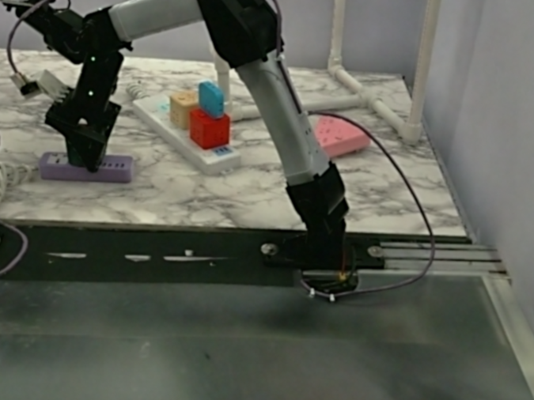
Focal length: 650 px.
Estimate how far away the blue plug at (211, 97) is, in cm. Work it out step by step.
Physical size: about 6.3 cm
Opposite edges: (211, 83), (211, 116)
Size in pixels = 116 - 83 = 33 px
Distance from the camera = focal length * physical size / size in pixels = 650 * 6.3 / 33 = 124.1 cm
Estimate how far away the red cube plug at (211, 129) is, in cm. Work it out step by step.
Physical size: about 8.0 cm
Opposite edges: (189, 129), (230, 129)
Size in pixels = 230 - 189 = 41 px
Distance from the camera = focal length * physical size / size in pixels = 650 * 8.0 / 41 = 126.8 cm
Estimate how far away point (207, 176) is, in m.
1.238
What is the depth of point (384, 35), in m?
1.696
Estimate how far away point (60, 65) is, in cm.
155.9
